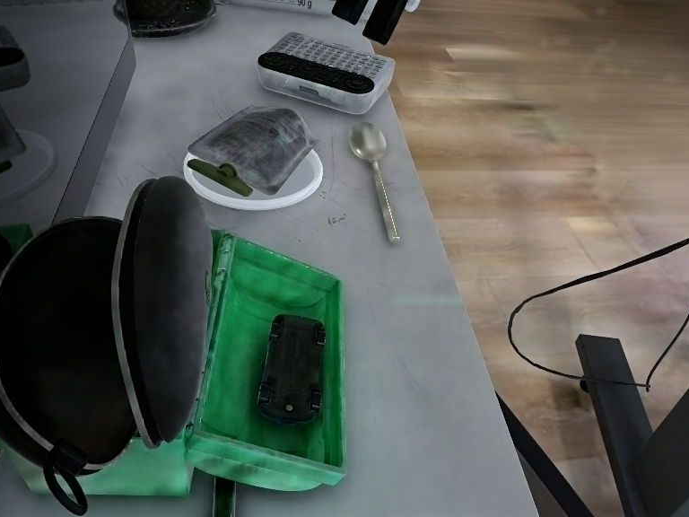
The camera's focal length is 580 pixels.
the black case located at (102, 342) depth value: 29 centimetres
estimated depth of the metal spoon located at (360, 135): 56 centimetres
farther from lens, the sachet located at (258, 144) or the surface at (227, 487): the sachet located at (258, 144)
